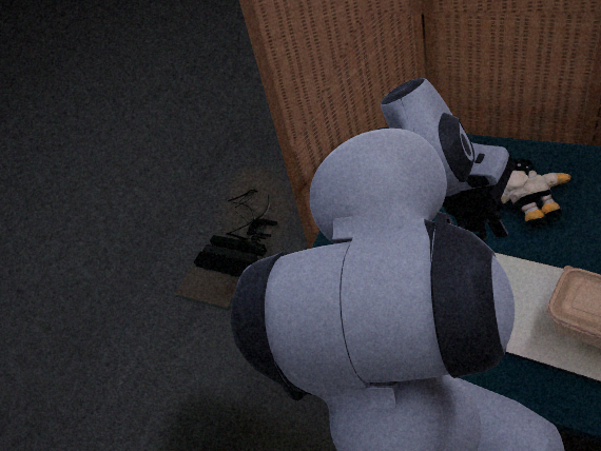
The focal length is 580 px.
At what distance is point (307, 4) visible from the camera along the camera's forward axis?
1611 millimetres

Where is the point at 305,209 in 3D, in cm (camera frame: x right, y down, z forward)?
(1.8, -6.1, 217.6)

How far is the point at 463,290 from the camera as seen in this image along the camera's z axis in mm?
385

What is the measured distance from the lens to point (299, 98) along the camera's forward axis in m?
1.829

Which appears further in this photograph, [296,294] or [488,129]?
[488,129]

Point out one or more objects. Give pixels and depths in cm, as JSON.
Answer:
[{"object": "beige food container", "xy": [599, 342], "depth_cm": 100.4}]

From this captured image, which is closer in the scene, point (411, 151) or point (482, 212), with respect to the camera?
point (411, 151)

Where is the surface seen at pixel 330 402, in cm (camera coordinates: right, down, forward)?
(2.4, 14.2, 46.9)

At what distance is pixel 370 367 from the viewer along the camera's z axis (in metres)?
0.415

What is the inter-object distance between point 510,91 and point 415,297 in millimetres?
1549

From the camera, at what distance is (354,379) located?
1.424ft

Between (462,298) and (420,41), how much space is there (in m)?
1.503

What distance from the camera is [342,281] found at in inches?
16.40

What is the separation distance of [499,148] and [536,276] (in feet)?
1.415

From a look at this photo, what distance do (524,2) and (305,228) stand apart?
1.091m

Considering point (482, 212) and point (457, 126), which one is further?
point (482, 212)

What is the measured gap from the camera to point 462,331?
1.259ft

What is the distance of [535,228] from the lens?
4.112 feet
